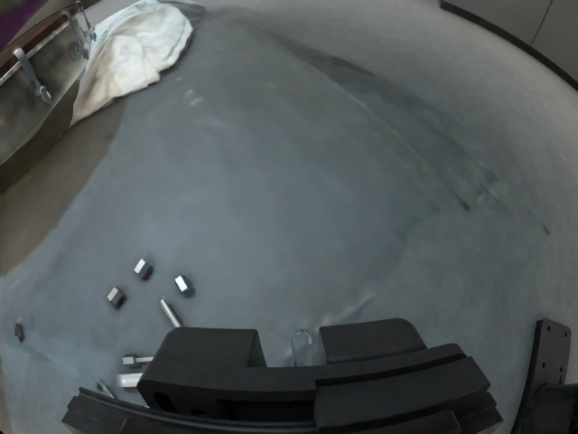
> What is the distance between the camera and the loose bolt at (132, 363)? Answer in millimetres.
About 160 mm.
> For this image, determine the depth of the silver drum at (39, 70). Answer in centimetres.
About 18.5 cm.
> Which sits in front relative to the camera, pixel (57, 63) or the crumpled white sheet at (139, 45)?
Pixel (57, 63).
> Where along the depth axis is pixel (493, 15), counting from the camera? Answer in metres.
About 0.523 m.
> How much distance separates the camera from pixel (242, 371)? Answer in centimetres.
About 3.7 cm.
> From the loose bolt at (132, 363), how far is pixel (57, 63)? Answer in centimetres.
About 38.0 cm.
